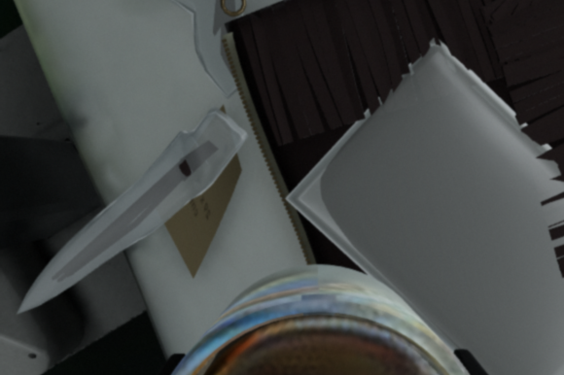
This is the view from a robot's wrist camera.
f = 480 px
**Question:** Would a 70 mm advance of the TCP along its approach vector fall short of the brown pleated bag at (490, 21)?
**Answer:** yes

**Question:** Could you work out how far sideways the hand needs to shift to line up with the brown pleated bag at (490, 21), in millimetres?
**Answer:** right 78 mm

